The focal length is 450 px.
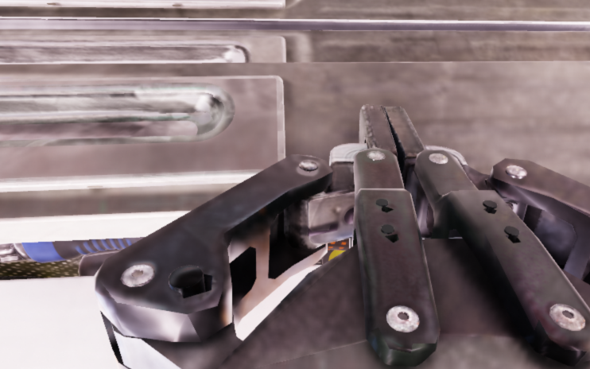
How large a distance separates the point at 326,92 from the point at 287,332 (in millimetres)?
128

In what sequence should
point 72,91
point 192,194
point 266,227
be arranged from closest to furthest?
1. point 266,227
2. point 192,194
3. point 72,91

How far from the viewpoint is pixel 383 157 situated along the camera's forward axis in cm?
11.6

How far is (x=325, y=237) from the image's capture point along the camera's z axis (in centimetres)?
11.7

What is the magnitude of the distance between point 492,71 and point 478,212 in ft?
0.422

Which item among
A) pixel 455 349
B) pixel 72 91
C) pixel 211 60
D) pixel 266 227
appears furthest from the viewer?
pixel 211 60

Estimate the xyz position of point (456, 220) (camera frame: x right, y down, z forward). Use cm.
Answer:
(3.4, 0.8, 9.2)

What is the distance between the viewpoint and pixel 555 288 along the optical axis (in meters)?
0.071

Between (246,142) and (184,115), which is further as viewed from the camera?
(184,115)

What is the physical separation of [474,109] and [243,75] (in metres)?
0.098

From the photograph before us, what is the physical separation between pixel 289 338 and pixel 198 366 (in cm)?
1.6

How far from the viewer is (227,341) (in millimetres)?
79

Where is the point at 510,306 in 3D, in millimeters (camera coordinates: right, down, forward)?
(36, 20, 72)

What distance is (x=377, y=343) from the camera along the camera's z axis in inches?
2.58

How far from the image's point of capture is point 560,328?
0.212ft

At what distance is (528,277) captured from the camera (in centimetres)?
7.3

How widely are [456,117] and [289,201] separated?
104mm

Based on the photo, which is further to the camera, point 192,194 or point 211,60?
point 211,60

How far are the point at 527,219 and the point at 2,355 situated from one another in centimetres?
18.5

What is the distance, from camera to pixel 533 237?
8.1 centimetres

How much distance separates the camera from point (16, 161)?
16.3cm

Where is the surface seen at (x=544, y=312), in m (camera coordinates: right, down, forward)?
(0.039, 0.020, 0.067)

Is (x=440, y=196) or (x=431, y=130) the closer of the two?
(x=440, y=196)
